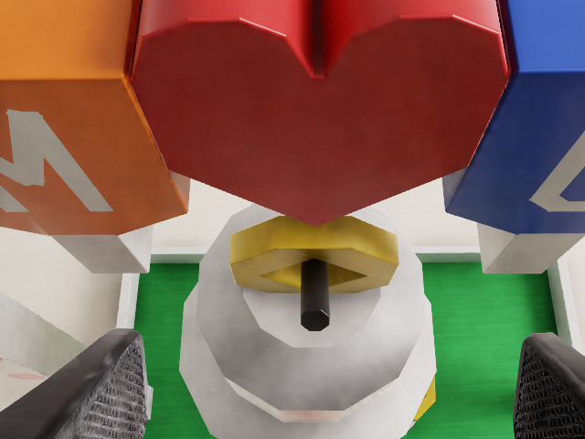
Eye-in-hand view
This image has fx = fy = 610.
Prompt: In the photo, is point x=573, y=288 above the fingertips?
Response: yes

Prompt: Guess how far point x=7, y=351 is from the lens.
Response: roughly 0.166 m

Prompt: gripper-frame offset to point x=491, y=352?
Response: right 0.092 m, then down 0.112 m, then forward 0.173 m

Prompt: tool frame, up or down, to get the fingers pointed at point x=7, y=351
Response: down

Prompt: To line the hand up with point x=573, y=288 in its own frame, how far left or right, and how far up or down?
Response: right 0.144 m, then down 0.091 m

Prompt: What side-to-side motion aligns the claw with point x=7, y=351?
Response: left 0.086 m

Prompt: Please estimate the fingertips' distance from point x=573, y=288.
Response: roughly 0.266 m

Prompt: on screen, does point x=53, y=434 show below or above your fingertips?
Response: below

